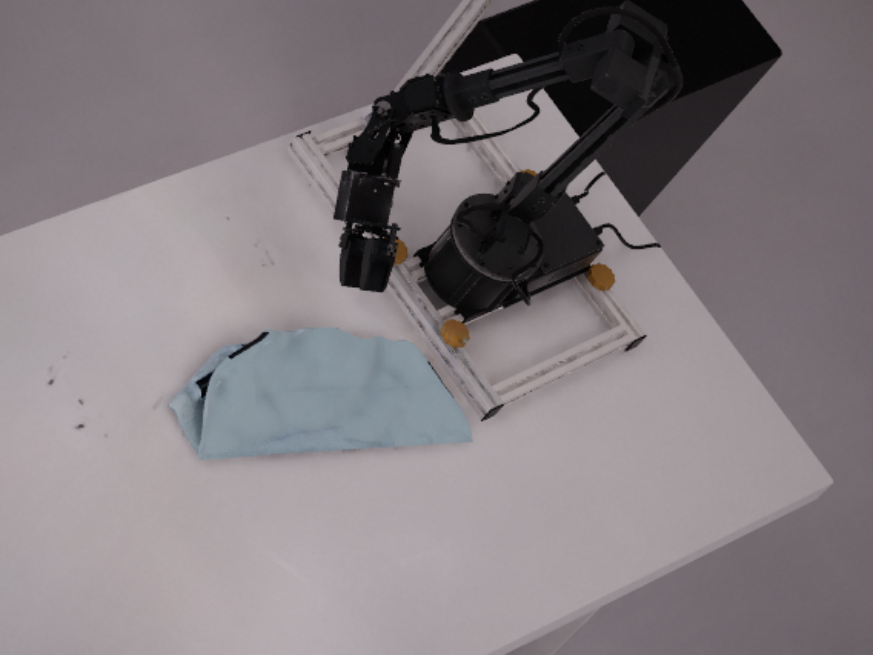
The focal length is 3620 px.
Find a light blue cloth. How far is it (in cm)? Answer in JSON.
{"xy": [325, 372], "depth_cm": 344.6}
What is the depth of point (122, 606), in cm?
320.6
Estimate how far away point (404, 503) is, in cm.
342.7
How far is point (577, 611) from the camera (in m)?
3.46
